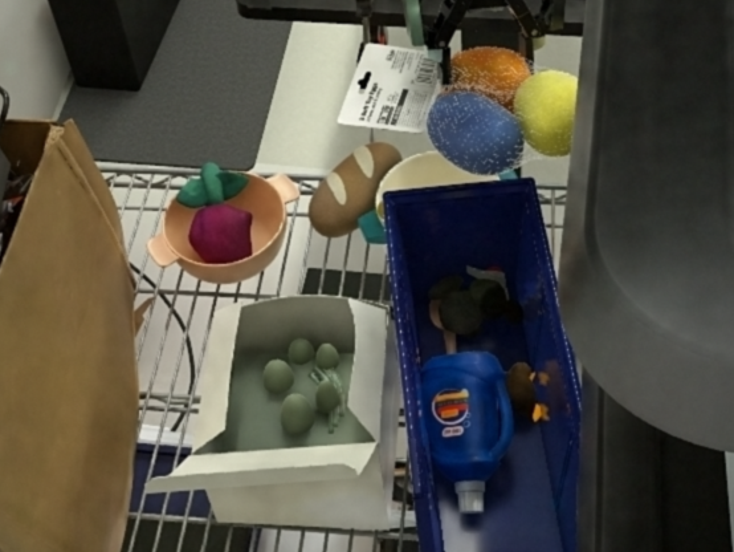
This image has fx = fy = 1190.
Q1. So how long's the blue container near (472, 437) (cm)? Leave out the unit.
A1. 12.6

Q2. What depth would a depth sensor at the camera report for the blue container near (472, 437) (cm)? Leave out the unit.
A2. 95.9

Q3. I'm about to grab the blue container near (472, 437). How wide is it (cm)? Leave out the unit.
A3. 7.0

